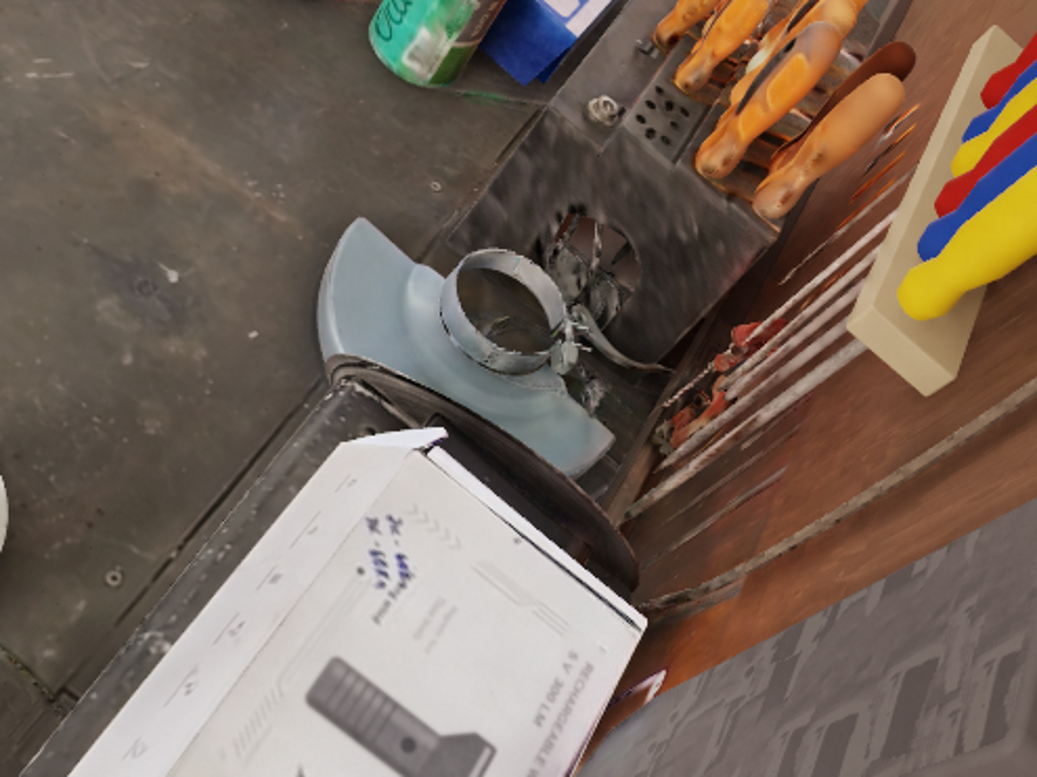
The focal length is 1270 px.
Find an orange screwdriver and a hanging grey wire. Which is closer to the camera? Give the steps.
Orange screwdriver: pixel (811, 42), depth ≈ 60.2 cm
Hanging grey wire: pixel (924, 459), depth ≈ 42.1 cm
Comparison: 42.1 < 60.2
Closer to the camera: hanging grey wire
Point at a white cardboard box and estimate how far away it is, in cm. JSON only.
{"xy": [451, 708], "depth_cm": 43.6}
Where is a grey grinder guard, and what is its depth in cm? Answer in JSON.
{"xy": [396, 294], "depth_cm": 70.4}
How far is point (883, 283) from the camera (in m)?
0.462
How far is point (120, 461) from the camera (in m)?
0.604
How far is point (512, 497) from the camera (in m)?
0.533
